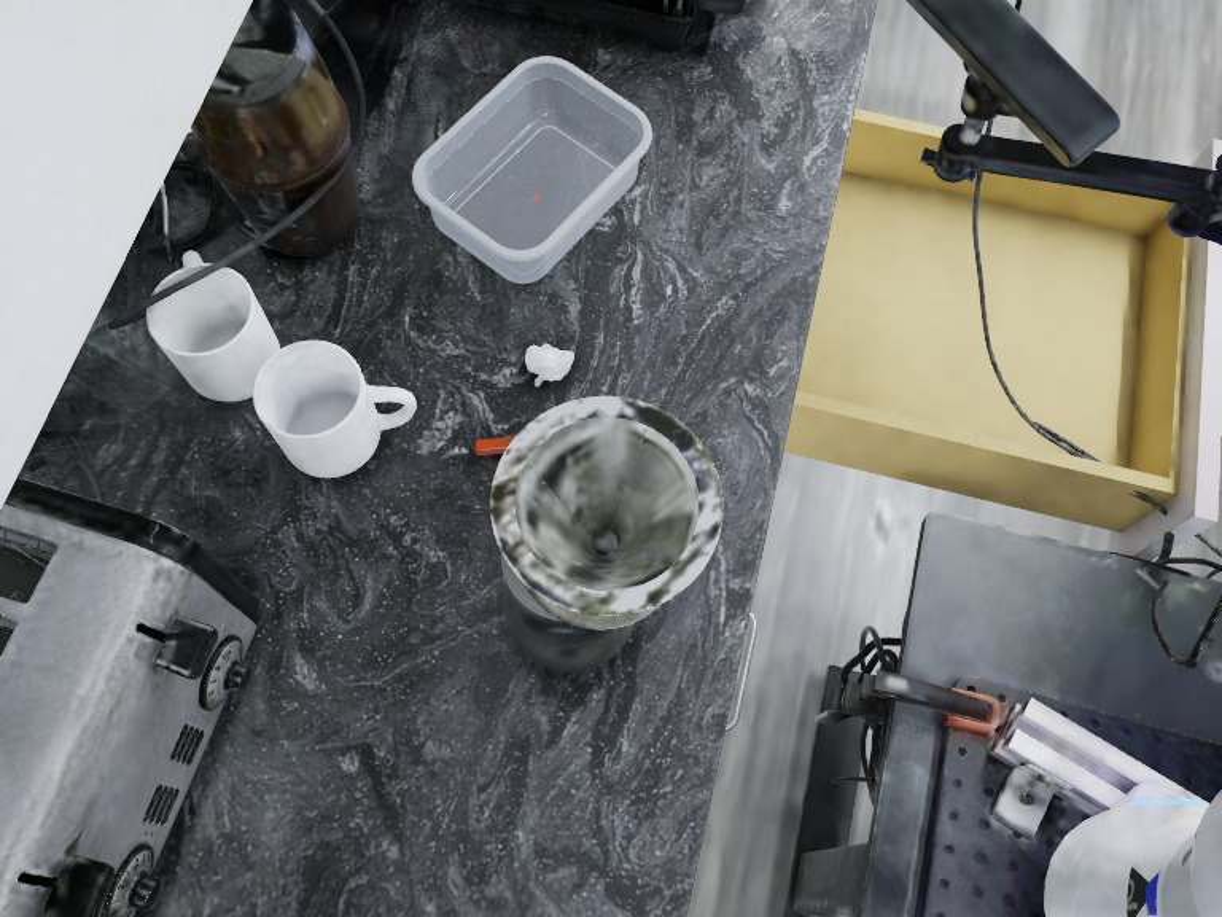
true width of the clear plastic container at pixel (x=519, y=204) = 183 mm
the white cup at pixel (x=306, y=425) width estimate = 105 mm
3D dist the white cup at pixel (x=306, y=425) to the metal cone coffee dripper at pixel (x=578, y=505) = 326 mm
width of the metal cone coffee dripper = 122 mm
